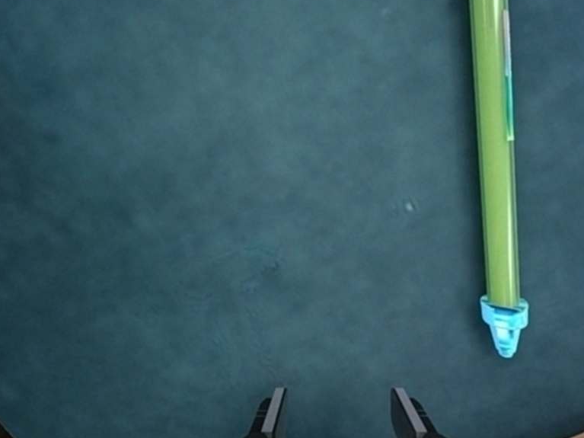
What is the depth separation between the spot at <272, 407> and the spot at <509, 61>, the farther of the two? 2.9 centimeters
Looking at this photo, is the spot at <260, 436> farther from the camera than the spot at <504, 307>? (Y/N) N
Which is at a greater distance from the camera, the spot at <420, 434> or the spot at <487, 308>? the spot at <487, 308>
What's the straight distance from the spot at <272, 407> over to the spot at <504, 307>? 18.6 centimeters
